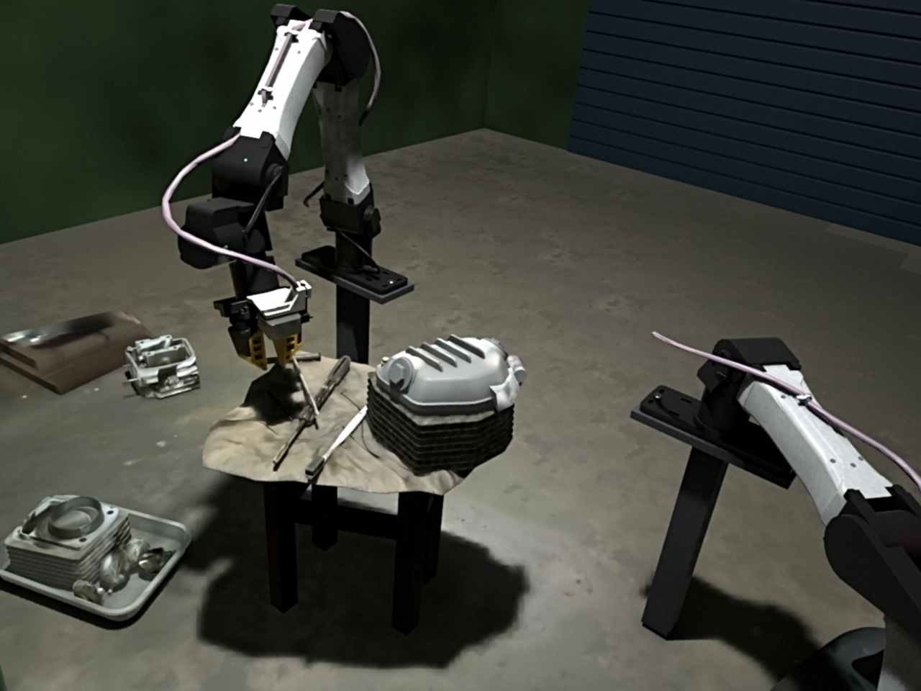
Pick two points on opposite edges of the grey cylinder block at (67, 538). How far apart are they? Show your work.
Physical span ≈ 12.6 cm
Edge pixels: (58, 582), (77, 496)
Span in the image = sqrt((77 - 58)^2 + (582 - 496)^2) = 88 px
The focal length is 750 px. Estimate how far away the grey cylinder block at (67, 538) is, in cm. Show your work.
Distance from the camera = focal length * physical span / span in the image = 750 * 12.6 / 88 = 107.4 cm
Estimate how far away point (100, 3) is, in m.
2.124
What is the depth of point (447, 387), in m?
0.879
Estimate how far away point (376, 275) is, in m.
1.273
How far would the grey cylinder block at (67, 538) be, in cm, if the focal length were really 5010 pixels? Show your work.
Distance from the camera = focal length * physical span / span in the image = 5010 * 12.6 / 88 = 717.3 cm
